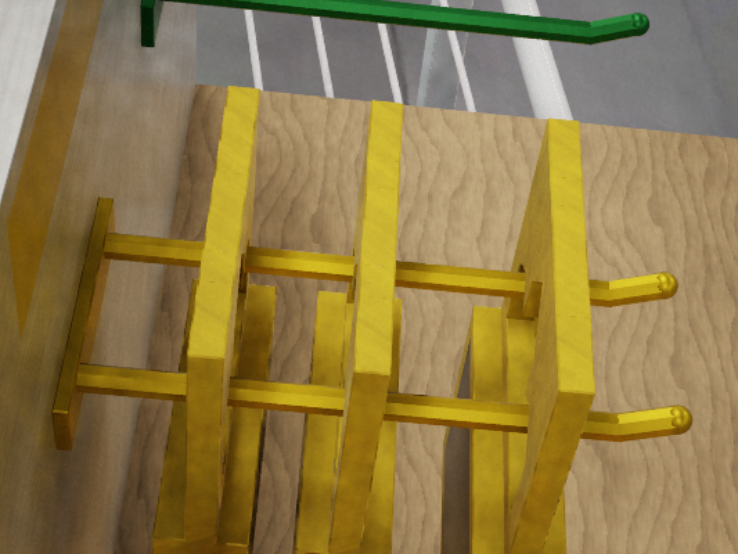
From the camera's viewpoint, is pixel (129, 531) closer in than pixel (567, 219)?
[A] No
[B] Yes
[A]
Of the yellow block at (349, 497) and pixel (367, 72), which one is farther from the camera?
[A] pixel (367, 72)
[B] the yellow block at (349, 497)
[A]
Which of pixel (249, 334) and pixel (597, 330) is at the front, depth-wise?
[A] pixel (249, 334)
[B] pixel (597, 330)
[A]
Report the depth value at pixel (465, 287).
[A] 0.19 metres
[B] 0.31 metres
[B]
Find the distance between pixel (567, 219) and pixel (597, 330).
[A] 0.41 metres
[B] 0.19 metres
[B]
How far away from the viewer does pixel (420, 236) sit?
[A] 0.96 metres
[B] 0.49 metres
[B]
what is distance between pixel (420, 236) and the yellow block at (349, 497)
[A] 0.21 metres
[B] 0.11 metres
[A]
